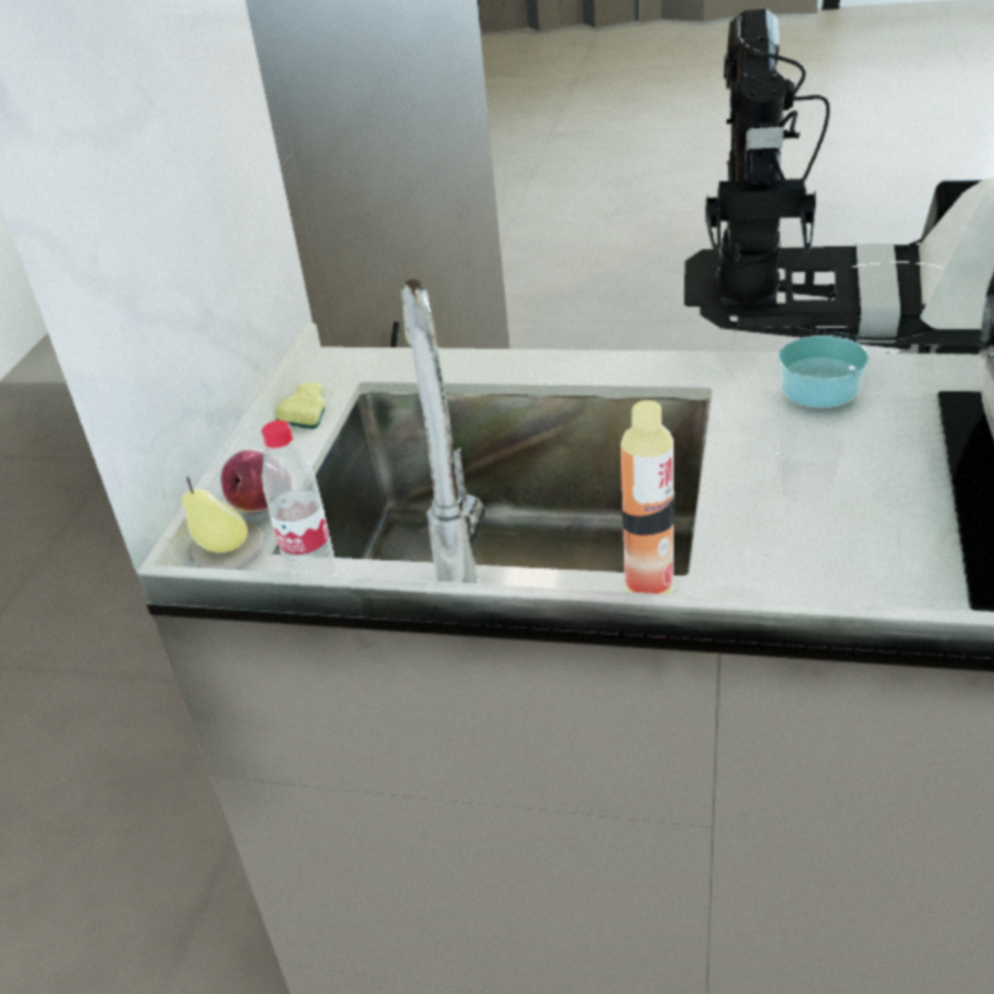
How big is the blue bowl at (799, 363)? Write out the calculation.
Actual size: about 10.0 cm
Edge pixels: (781, 371), (864, 371)
Size in pixels = 864 - 781 = 83 px
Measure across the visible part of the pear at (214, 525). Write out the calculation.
Actual size: about 8.5 cm
Edge pixels: (181, 501), (241, 545)
Size in pixels = sqrt((241 - 181)^2 + (545 - 501)^2) = 74 px
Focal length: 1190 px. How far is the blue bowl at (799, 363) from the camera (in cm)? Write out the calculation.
Depth = focal length * actual size / size in pixels = 1190 * 10.0 / 83 = 143.4 cm
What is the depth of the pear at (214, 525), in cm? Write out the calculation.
Depth = focal length * actual size / size in pixels = 1190 * 8.5 / 74 = 136.7 cm
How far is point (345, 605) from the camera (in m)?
1.298
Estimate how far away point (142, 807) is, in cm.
224.5
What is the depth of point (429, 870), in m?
1.584
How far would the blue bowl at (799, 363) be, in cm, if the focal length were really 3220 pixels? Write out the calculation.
Depth = focal length * actual size / size in pixels = 3220 * 10.0 / 83 = 388.0 cm
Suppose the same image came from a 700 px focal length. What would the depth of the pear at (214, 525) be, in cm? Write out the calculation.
Depth = focal length * actual size / size in pixels = 700 * 8.5 / 74 = 80.4 cm
